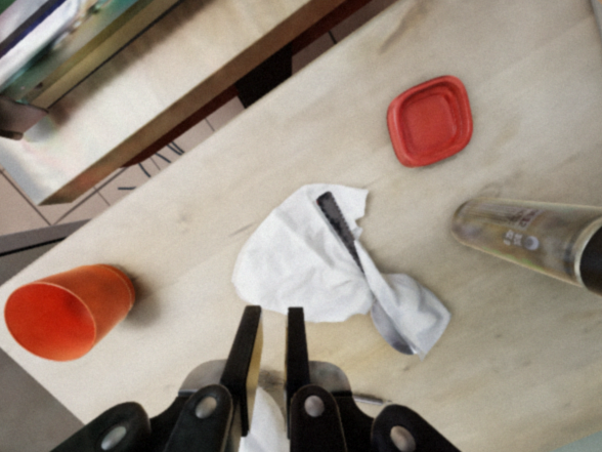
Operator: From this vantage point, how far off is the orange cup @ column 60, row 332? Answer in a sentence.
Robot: In this image, the depth of the orange cup @ column 60, row 332 is roughly 180 millimetres.
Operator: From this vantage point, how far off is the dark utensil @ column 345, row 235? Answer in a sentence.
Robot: From where the picture was taken, the dark utensil @ column 345, row 235 is about 195 millimetres away.
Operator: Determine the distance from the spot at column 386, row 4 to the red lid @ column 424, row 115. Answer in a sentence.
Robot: From the spot at column 386, row 4 to the red lid @ column 424, row 115 it is 1202 millimetres.
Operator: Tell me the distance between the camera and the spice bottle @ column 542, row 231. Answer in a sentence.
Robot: The depth at the spice bottle @ column 542, row 231 is 133 millimetres.
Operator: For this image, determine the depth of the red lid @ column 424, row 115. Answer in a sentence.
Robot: The red lid @ column 424, row 115 appears at a camera distance of 179 millimetres.
